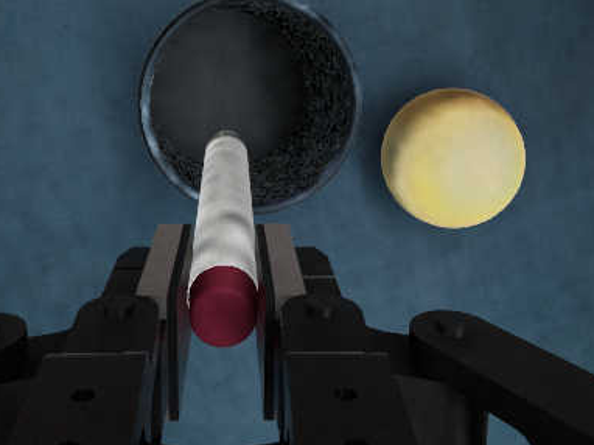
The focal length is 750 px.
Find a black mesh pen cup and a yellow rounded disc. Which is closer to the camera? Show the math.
Black mesh pen cup: at (193, 64), depth ≈ 36.5 cm
Yellow rounded disc: at (462, 175), depth ≈ 32.3 cm
Depths: 32.3 < 36.5
Answer: yellow rounded disc
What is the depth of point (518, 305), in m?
0.403
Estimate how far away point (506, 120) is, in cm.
33.5
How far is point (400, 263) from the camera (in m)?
0.392
